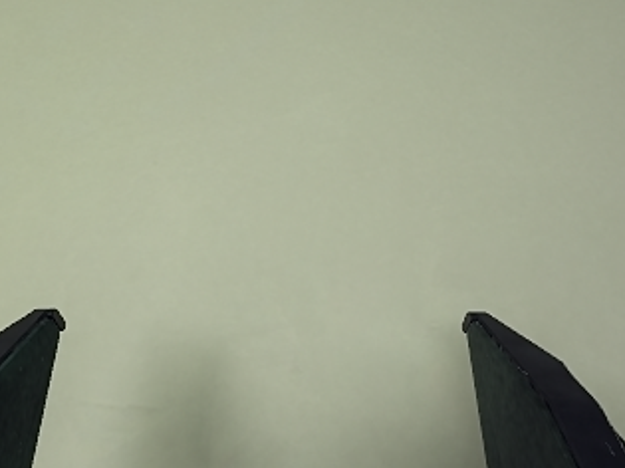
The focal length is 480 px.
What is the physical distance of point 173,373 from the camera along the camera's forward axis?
0.144 m

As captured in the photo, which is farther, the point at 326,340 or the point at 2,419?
the point at 326,340

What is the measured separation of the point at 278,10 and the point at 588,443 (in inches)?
8.25

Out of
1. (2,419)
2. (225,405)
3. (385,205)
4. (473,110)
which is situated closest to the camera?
(2,419)

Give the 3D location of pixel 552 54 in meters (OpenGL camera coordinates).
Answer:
(0.098, 0.073, -0.212)

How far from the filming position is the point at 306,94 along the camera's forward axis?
20.0 cm

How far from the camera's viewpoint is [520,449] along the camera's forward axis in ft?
0.256

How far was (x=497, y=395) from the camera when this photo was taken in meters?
0.086

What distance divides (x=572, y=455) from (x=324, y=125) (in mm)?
148

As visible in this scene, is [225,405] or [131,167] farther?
[131,167]

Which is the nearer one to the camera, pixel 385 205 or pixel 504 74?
pixel 385 205

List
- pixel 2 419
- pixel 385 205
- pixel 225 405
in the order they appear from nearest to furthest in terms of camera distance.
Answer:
pixel 2 419, pixel 225 405, pixel 385 205

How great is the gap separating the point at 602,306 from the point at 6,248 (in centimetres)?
19.9

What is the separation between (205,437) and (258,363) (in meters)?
0.026

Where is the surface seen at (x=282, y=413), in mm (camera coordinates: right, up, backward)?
(-9, -53, -140)

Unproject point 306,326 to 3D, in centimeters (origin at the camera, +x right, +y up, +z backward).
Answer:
(-0.2, -2.9, -15.3)

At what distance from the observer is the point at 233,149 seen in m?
0.186

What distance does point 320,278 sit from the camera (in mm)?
161

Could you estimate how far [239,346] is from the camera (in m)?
0.149

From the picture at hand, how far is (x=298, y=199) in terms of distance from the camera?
176 millimetres

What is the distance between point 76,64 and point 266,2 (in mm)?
89

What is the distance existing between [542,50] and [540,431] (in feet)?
0.610

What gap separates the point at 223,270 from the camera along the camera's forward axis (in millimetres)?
161
